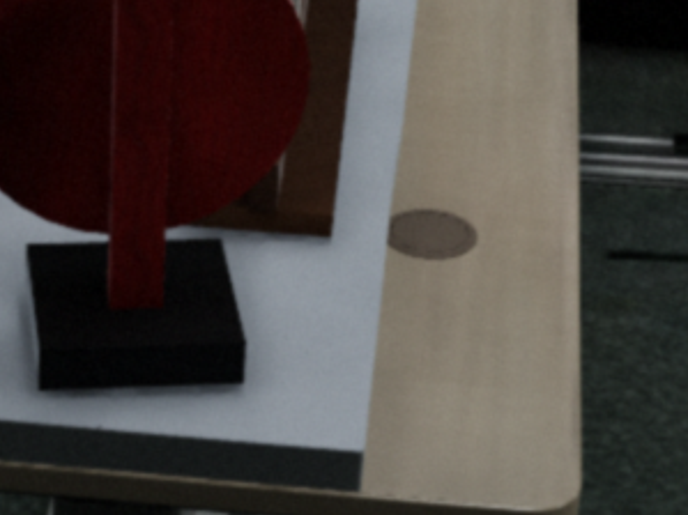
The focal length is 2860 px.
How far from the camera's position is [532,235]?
1588 millimetres

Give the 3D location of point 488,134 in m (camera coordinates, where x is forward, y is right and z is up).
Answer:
(1.685, 0.085, 0.072)

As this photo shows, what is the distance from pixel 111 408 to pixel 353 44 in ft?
1.31

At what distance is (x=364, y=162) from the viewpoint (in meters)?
1.60

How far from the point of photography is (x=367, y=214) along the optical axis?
155.3 centimetres

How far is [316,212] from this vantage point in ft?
4.99

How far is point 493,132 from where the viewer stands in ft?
5.54

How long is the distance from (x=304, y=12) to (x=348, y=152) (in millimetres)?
125

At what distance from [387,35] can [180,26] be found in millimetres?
384

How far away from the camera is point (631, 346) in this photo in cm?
265.3

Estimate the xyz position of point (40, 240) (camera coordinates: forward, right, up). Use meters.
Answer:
(1.510, -0.160, 0.009)

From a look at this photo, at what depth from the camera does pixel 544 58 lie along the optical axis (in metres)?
1.77

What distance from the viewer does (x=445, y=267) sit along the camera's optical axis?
5.093ft

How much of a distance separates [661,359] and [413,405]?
1.23 metres
